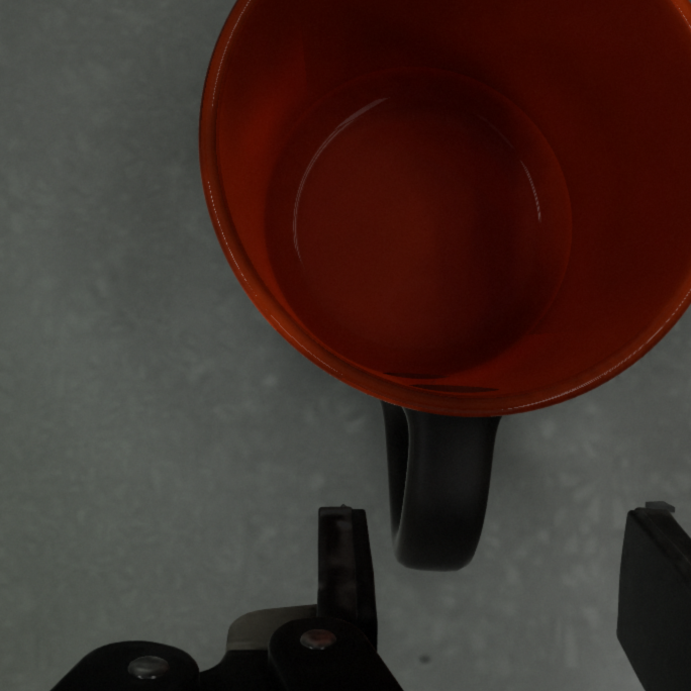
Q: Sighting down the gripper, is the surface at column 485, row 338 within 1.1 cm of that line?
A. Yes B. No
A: B. No
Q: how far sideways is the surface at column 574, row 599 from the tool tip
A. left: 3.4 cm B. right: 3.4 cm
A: B. right: 3.4 cm
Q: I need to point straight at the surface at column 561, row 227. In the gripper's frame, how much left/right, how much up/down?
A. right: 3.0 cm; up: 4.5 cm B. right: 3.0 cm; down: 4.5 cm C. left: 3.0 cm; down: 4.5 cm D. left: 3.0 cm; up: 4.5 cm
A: A. right: 3.0 cm; up: 4.5 cm
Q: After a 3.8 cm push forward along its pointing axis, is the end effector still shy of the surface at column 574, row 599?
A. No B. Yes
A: B. Yes
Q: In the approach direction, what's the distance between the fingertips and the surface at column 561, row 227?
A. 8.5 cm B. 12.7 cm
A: A. 8.5 cm
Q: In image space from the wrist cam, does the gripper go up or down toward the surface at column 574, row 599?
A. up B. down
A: B. down
